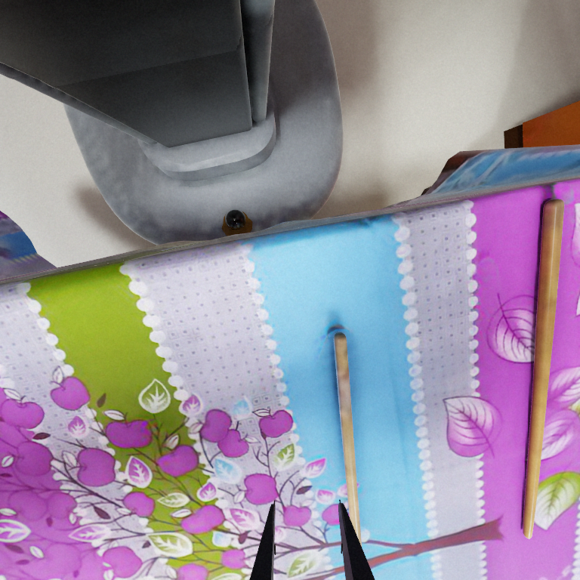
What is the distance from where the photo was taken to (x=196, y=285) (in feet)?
0.404

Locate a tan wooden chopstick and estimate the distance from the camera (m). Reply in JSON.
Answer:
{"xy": [347, 433], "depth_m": 0.143}

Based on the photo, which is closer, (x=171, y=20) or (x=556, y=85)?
(x=171, y=20)

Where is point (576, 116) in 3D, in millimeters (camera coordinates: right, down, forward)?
(683, -413, 598)

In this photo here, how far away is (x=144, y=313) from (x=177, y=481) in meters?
0.106

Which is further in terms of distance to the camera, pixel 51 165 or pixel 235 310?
pixel 51 165

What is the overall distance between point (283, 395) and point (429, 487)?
12.4cm

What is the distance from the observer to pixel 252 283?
4.95 inches

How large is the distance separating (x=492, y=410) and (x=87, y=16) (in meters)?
0.318

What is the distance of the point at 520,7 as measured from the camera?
70.8 centimetres

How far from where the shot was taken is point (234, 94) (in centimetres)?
27.4

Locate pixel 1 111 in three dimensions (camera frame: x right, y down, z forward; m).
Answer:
(-0.754, -0.468, 0.658)

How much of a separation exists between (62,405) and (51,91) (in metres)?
0.257

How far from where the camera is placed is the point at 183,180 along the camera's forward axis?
0.498 meters

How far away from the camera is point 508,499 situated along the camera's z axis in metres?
0.177

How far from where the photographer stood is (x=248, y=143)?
436 millimetres

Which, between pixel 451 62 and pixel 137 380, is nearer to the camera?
pixel 137 380

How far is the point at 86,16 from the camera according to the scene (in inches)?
5.08

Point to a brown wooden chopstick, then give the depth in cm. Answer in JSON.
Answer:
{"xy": [547, 329], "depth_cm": 13.8}
